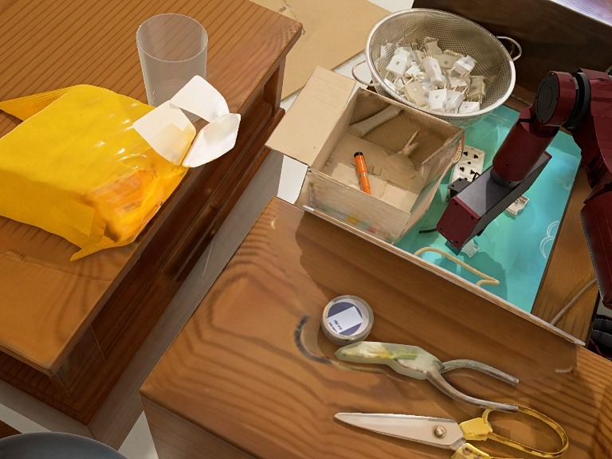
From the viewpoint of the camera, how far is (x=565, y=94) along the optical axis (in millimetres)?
673

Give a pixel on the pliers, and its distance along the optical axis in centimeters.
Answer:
(412, 363), 66.0 centimeters

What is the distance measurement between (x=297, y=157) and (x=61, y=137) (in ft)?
1.01

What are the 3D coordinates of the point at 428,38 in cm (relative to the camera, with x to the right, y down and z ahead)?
(21.5, -33.5, 114.0)

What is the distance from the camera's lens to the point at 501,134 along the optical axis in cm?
108.7

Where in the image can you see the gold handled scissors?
(476, 429)

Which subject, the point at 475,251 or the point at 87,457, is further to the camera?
the point at 475,251

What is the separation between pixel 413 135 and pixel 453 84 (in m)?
0.15

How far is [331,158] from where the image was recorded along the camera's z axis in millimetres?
1010

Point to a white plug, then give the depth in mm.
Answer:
(436, 101), 1039 mm

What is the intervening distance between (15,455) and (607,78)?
0.68 meters

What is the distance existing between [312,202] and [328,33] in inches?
32.05

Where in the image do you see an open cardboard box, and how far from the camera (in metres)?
[393, 162], 1.022 metres

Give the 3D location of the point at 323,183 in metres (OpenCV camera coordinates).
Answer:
(0.024, -0.061, 0.865)

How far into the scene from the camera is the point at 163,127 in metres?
0.69

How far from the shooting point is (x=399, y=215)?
851 mm

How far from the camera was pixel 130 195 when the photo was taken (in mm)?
673

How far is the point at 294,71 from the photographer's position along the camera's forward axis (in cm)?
148.8

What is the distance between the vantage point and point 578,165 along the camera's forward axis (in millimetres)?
1074

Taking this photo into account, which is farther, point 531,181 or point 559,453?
point 531,181

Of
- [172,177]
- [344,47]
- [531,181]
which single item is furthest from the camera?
[344,47]
